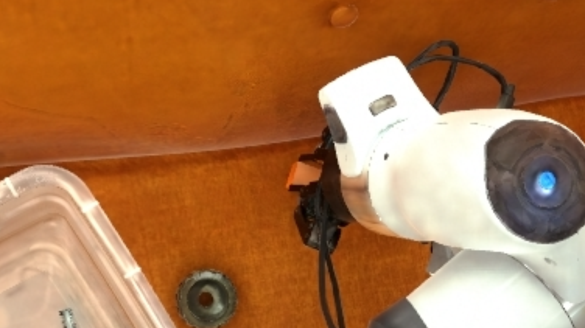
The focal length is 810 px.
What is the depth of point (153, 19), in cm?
60.6
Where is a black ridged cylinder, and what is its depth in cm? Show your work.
Position in the image: (224, 285)
Opposite edges: (174, 300), (238, 300)
Size in the image = 238 - 174 = 64 px
Physical size: about 6.2 cm
Distance = focal length * physical size / size in the image = 810 * 6.2 / 64 = 78.5 cm
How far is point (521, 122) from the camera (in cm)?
45.7
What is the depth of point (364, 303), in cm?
84.2
